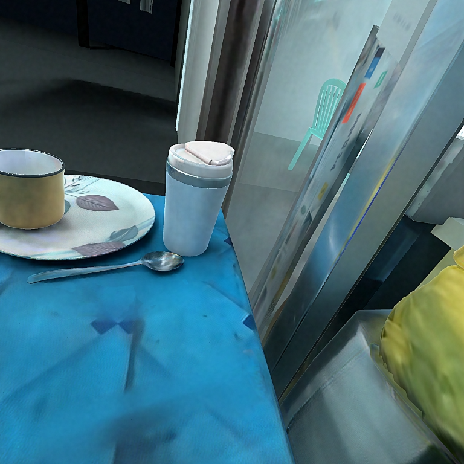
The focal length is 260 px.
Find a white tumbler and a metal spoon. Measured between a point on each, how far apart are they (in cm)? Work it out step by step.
White tumbler: at (184, 191), depth ~ 32.3 cm
Metal spoon: at (168, 263), depth ~ 36.7 cm
Offset in the image plane ~ 9.8 cm
Depth offset = 36.7 - 32.3 = 4.4 cm
Distance = sqrt(offset in the image plane**2 + depth offset**2) = sqrt(9.8**2 + 4.4**2) = 10.7 cm
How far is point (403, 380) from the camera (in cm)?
26.5
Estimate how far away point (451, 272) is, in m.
0.23
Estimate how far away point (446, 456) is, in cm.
23.6
